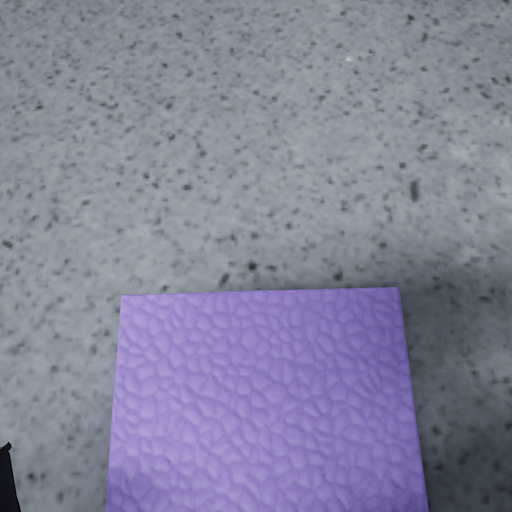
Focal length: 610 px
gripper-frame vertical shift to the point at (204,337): 2 cm up
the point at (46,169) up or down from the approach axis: up
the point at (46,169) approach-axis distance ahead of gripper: 11 cm
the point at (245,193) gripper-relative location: 0 cm left, 4 cm up, 11 cm forward
